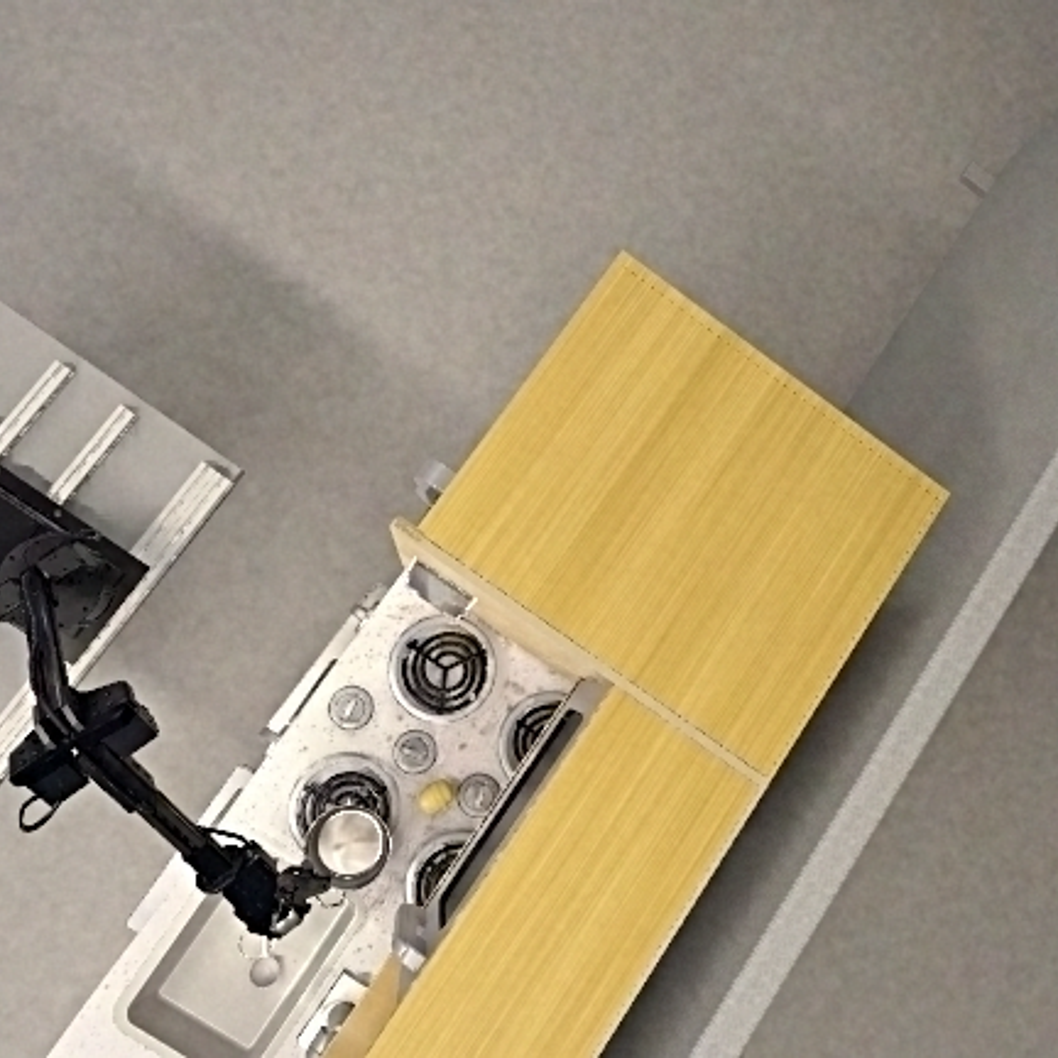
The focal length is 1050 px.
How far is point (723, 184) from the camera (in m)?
2.10
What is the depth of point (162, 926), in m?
1.22
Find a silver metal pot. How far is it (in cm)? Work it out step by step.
Position in the image: (361, 836)
Endpoints: (323, 814), (372, 881)
Apparent size = √((372 − 323)² + (881 − 814)²) = 83 px
True size ≈ 9.8 cm
Distance from the camera = focal length × true size / apparent size = 1050 × 9.8 / 83 = 124.0 cm
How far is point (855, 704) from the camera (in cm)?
107.1
